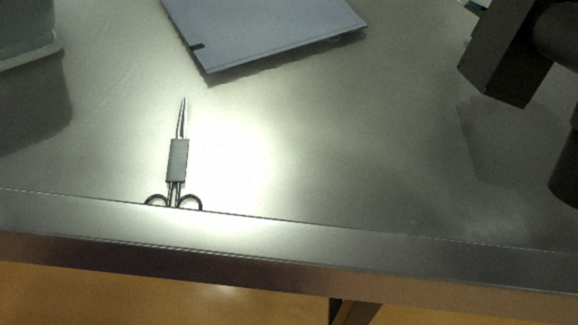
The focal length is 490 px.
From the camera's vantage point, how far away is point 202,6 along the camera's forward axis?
0.571m

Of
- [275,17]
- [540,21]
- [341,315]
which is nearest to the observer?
[540,21]

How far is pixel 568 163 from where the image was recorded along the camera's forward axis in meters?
0.308

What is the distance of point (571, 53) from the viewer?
13.06 inches

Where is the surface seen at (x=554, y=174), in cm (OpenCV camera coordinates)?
(17.5, 0.8, 32.0)

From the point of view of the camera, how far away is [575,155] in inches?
11.91

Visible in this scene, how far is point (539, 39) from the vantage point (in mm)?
376

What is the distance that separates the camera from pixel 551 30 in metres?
0.359

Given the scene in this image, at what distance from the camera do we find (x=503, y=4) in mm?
448

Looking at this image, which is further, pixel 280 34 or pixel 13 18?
pixel 280 34

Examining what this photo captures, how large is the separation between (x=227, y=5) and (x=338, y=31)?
13.5 cm

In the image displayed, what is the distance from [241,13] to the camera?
56.7 centimetres

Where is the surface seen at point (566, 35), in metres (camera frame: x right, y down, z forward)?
(0.194, -0.088, 0.339)

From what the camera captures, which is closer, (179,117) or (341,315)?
(179,117)

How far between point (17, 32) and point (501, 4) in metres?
0.451

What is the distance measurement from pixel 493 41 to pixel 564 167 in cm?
17.5

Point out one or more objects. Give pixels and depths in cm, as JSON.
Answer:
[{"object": "steel scissors", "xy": [181, 155], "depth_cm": 44.7}]

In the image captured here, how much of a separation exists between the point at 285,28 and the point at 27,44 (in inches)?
10.79
